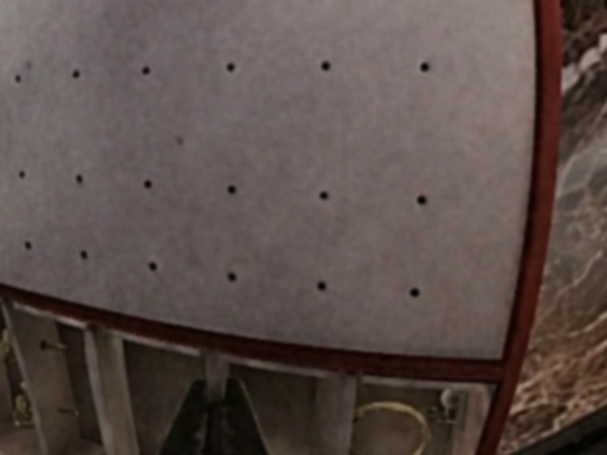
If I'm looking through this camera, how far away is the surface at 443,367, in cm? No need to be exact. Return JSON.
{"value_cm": 7}
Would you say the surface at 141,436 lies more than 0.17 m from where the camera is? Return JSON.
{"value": false}
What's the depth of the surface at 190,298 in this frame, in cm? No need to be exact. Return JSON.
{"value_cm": 8}
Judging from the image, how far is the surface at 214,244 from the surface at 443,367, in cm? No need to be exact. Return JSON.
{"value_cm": 4}
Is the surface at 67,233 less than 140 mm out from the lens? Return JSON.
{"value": true}
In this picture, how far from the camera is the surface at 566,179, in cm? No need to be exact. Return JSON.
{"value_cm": 13}
